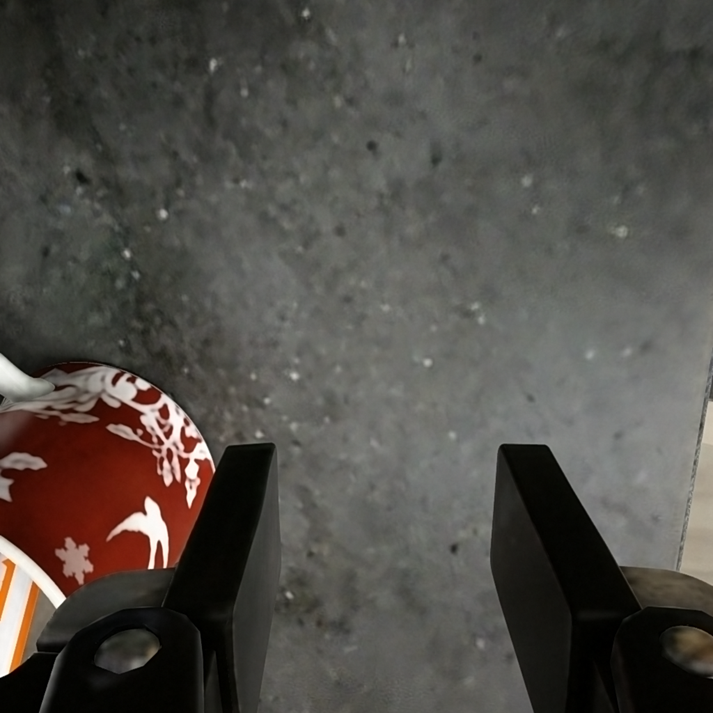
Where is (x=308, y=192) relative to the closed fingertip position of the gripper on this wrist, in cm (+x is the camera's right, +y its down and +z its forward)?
(-2.0, -7.3, 11.4)

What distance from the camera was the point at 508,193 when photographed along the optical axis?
20.7 centimetres

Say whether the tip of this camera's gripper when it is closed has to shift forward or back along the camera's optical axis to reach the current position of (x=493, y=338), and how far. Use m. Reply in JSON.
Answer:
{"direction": "forward", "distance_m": 0.121}

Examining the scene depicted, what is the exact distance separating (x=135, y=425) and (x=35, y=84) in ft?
0.375

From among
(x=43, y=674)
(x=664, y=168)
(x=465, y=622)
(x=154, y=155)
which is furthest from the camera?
(x=465, y=622)

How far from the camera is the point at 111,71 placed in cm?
21.3

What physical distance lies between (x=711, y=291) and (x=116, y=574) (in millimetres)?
193

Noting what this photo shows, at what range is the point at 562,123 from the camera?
198 millimetres

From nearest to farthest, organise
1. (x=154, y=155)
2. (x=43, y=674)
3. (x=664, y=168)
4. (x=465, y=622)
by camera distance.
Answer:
(x=43, y=674) < (x=664, y=168) < (x=154, y=155) < (x=465, y=622)

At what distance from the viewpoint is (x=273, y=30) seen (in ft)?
0.662

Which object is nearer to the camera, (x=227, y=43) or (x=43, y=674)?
(x=43, y=674)

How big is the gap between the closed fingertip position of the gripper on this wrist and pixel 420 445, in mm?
141

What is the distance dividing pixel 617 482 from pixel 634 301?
6.4 centimetres

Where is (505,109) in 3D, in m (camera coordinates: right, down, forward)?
(0.043, -0.071, 0.199)

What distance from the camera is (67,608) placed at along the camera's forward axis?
69mm

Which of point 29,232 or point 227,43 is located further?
point 29,232

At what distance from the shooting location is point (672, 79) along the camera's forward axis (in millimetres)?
189

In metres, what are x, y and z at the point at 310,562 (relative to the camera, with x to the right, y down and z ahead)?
(-0.018, 0.081, 0.268)

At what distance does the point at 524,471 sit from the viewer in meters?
0.090

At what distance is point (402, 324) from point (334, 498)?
74mm

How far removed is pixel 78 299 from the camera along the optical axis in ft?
0.800

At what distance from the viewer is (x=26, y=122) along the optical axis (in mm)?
224

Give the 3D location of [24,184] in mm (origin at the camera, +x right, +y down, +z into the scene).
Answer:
(-112, -58, 232)

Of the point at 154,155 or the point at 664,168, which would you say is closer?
the point at 664,168

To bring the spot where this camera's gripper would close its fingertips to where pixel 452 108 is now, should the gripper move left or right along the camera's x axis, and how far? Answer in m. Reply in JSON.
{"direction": "right", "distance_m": 0.023}

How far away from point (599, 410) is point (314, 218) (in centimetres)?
11.3

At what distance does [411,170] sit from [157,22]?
0.289ft
